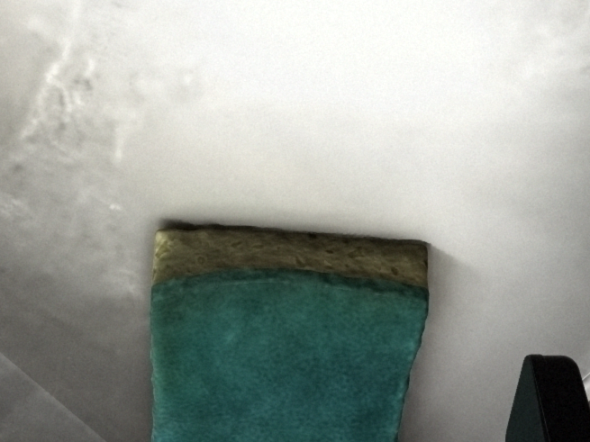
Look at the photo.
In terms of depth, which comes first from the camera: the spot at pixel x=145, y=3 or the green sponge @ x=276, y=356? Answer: The spot at pixel x=145, y=3.
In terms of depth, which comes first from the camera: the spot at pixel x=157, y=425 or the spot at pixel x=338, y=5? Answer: The spot at pixel x=338, y=5.
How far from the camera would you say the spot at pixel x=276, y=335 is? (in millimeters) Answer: 251 millimeters.
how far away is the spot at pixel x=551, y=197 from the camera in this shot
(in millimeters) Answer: 245 millimeters.
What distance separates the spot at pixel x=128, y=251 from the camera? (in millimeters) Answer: 261 millimeters.
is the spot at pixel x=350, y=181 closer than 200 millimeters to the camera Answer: No.
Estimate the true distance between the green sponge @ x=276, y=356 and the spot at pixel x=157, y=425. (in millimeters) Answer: 44 millimeters.
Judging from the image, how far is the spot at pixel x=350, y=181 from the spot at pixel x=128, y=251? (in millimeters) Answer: 64 millimeters.
